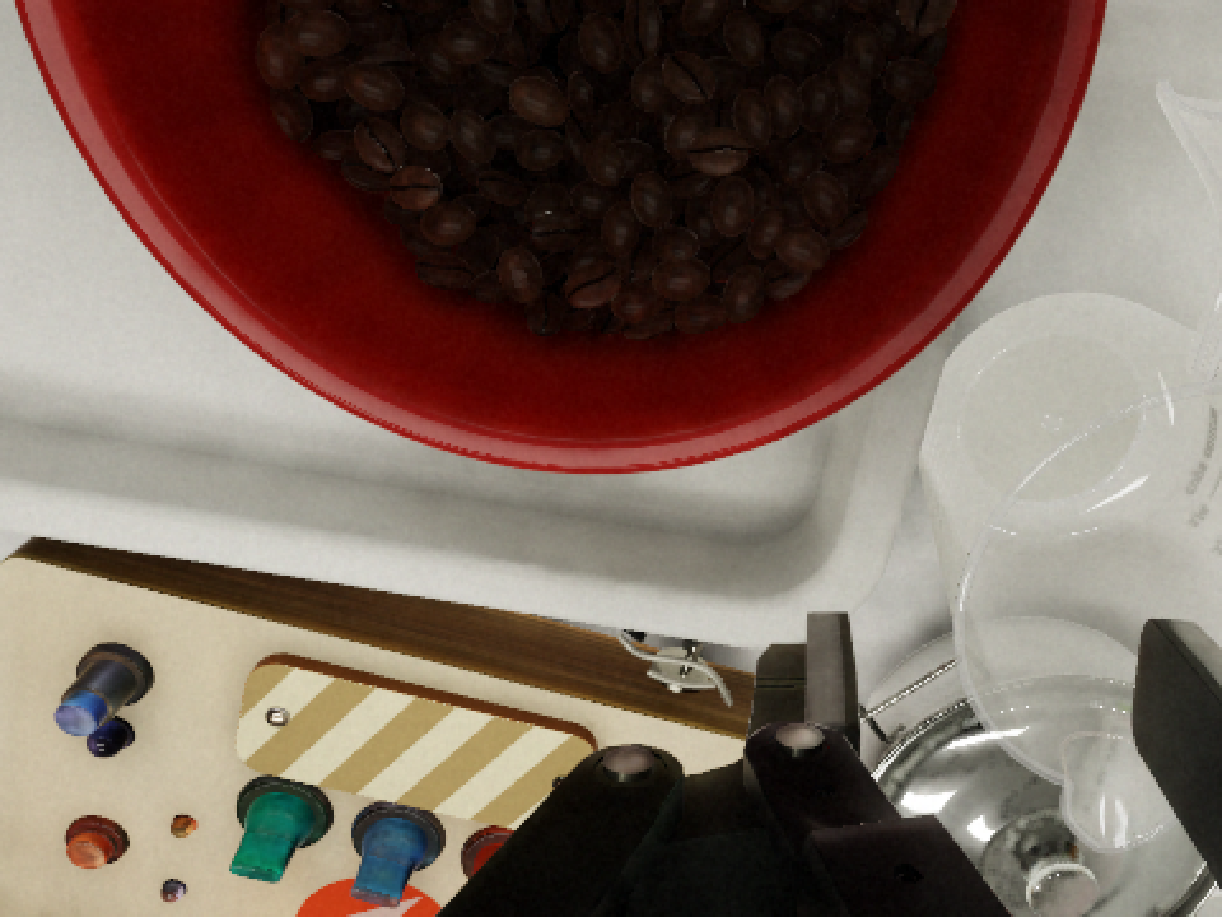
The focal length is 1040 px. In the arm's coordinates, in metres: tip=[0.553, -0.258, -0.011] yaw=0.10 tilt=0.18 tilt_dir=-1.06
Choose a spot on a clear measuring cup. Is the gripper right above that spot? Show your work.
Clear measuring cup: pixel (1144, 492)
Going straight down, the gripper lands at: (940, 545)
Offset right in the picture ~ 0.063 m
Offset up in the picture ~ -0.016 m (as if seen from straight overhead; perspective puts the point's pixel above the landing spot)
Picture right, in the arm's axes = (cos(yaw), sin(yaw)) = (cos(0.10), sin(0.10)) = (0.995, 0.100)
Picture up, in the arm's axes = (-sin(yaw), cos(yaw)) = (-0.100, 0.995)
Move = offset right * picture right + offset up * picture up = 0.063 * (0.995, 0.100) + (-0.016) * (-0.100, 0.995) = (0.064, -0.010) m
New position = tip + move = (0.553, -0.258) + (0.064, -0.010) = (0.617, -0.268) m
Length of the move = sqrt(0.064**2 + (-0.010)**2) = 0.065 m
Lined up (within 0.02 m)? 0.065 >= 0.02, so no
